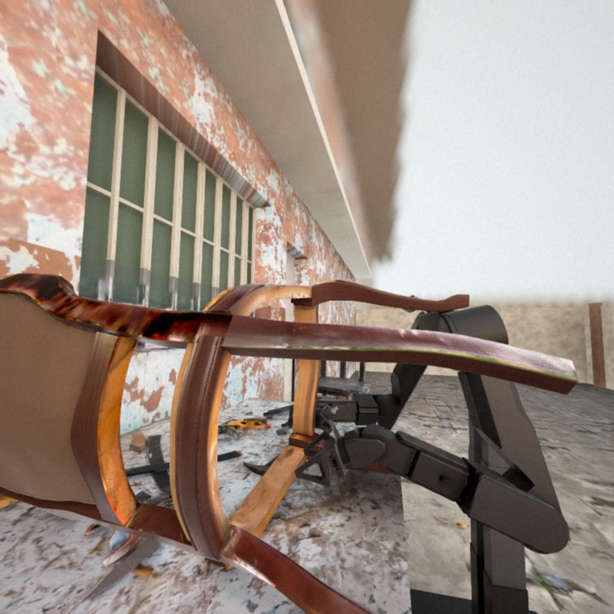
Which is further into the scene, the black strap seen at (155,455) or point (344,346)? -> the black strap seen at (155,455)
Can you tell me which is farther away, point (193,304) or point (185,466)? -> point (193,304)
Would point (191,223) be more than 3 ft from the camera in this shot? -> yep
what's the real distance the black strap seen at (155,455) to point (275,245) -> 6.4 ft
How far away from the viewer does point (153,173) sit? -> 4.6 ft
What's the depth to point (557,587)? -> 4.5 ft
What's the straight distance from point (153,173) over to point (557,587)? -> 9.4 ft
